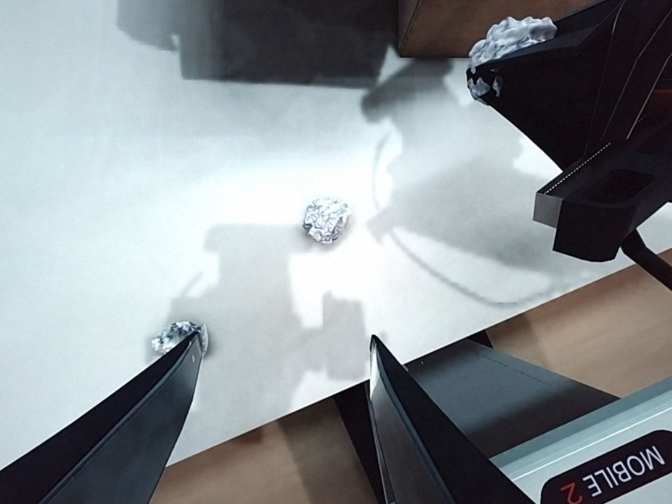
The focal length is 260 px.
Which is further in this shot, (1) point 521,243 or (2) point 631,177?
(1) point 521,243

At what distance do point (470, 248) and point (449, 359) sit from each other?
54.5cm

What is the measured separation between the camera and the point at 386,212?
21.4 centimetres

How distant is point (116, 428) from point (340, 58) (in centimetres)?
26.2

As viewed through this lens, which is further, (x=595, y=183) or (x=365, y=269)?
(x=365, y=269)

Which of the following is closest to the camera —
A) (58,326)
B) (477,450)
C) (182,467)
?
(477,450)

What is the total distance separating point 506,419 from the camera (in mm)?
447

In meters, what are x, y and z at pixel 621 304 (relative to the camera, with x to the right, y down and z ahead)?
(1.012, 0.185, 1.045)

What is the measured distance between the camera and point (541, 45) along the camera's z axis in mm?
105

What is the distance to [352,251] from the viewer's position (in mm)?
211

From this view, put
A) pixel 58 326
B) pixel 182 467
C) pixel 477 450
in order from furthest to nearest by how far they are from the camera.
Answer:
pixel 182 467 → pixel 58 326 → pixel 477 450

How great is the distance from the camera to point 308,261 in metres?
0.207

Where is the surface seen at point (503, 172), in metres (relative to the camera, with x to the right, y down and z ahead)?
(0.133, -0.065, 0.223)

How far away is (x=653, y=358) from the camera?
1050mm

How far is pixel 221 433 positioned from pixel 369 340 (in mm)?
136

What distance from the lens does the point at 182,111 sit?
7.90 inches

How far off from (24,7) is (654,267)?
420 millimetres

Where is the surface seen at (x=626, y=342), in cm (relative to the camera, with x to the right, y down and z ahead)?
(101.9, 31.8, 104.3)

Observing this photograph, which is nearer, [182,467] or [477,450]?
[477,450]

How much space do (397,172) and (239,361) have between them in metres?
0.197

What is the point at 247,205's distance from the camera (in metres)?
0.204

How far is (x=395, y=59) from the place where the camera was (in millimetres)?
218

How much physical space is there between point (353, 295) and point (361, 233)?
0.050 metres
